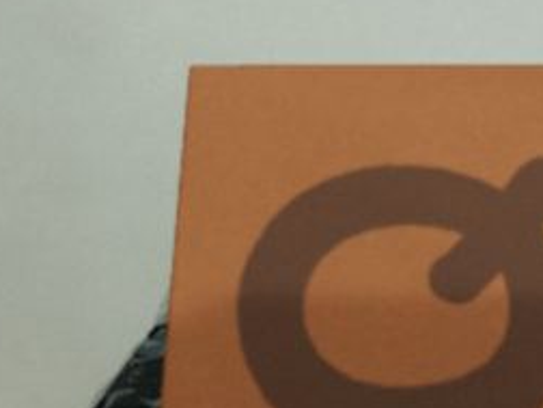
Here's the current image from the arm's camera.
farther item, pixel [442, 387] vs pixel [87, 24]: Pixel [87, 24].
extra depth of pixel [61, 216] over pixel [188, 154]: 118 millimetres.
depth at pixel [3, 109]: 223 millimetres.
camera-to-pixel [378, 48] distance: 227 millimetres.
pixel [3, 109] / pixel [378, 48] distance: 88 millimetres.
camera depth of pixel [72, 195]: 218 millimetres.
